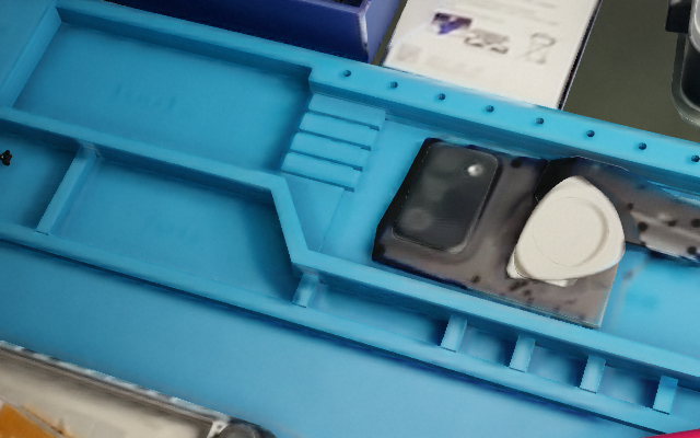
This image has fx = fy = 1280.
> does the white pick near (588, 227) sit further than 81 cm away from the lens
A. Yes
B. No
B
> Looking at this photo, what's the depth of pixel (569, 11)?
A. 40 cm
B. 4 cm
C. 9 cm
D. 19 cm
A
> What's the z-distance of pixel (0, 333) from the camera?
A. 37 cm
B. 15 cm
C. 56 cm
D. 24 cm
A
> Say whether pixel (531, 162) is located less than 28 cm from the camera that shot this.
A. No
B. Yes
A
